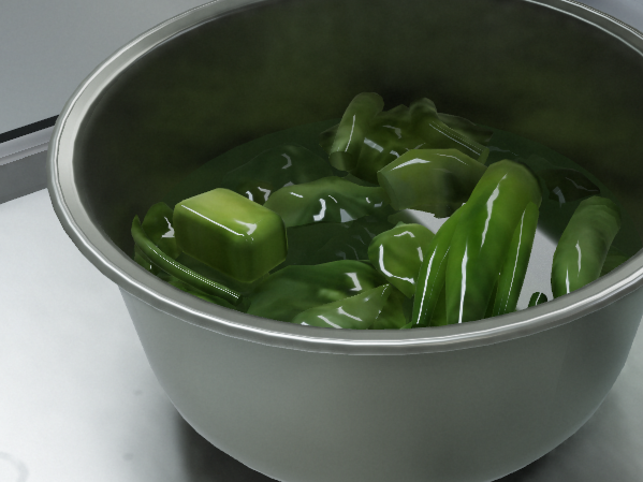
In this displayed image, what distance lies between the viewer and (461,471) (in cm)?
38.6

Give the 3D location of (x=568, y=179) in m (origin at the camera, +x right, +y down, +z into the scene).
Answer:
(0.068, -0.017, 0.447)

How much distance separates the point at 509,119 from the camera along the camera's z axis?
0.47 m

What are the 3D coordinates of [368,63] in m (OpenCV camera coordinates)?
(0.014, -0.052, 0.475)

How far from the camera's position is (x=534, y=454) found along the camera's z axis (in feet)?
1.30

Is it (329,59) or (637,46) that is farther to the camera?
(329,59)

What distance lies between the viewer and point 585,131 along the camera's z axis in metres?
0.45

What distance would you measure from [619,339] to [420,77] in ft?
0.40

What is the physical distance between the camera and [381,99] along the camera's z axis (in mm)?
476

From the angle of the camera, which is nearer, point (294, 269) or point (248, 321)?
point (248, 321)

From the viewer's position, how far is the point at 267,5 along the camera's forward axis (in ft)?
1.51

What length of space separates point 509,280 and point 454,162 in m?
0.05

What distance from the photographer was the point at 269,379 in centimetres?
36.5

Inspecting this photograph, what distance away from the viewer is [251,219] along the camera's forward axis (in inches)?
16.41

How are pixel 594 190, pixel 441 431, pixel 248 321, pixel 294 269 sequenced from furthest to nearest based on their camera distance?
pixel 594 190
pixel 294 269
pixel 441 431
pixel 248 321

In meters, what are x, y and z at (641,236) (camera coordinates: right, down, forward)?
(0.085, -0.001, 0.430)

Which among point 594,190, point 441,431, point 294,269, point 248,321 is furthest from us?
point 594,190

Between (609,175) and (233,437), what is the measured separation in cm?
13.2

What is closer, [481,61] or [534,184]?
[534,184]

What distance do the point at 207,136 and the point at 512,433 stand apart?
0.14 meters

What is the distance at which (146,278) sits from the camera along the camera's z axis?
35.9cm

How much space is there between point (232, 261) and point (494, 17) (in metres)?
0.11

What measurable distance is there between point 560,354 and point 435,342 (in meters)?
0.04
